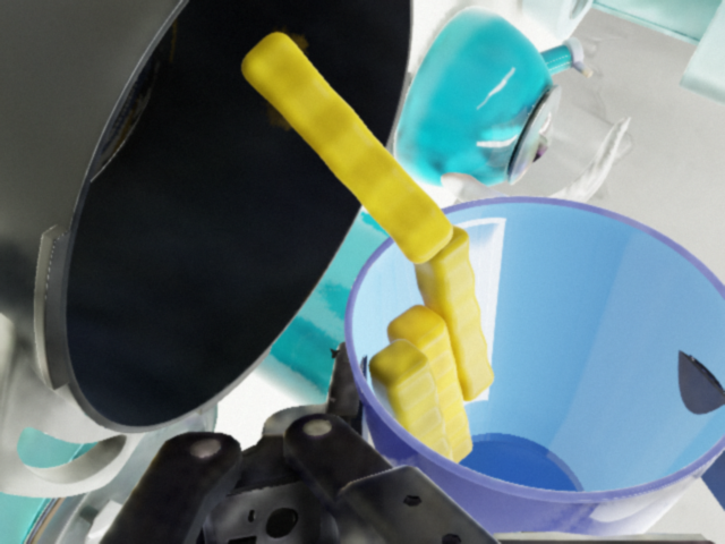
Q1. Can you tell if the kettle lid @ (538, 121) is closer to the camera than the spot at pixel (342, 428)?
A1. No

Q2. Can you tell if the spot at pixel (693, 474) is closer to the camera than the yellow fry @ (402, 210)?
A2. Yes

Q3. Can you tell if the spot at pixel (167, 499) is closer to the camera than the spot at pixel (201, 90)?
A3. Yes

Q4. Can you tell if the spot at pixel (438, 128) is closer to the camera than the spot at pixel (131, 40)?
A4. No

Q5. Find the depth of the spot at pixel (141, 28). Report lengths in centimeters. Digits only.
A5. 9.1

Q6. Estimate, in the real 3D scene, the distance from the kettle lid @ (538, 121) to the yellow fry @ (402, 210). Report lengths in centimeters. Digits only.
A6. 32.5

